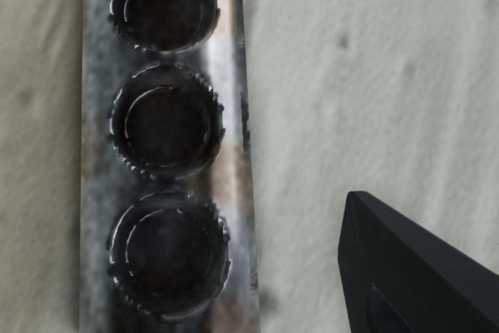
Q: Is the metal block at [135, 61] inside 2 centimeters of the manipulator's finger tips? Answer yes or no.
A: No.
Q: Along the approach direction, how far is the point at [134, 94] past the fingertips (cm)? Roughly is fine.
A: About 3 centimeters.
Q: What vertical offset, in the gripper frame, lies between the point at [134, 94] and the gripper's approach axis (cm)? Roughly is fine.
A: Up: 1 centimeter.
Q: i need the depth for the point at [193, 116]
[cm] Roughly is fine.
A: About 13 centimeters.
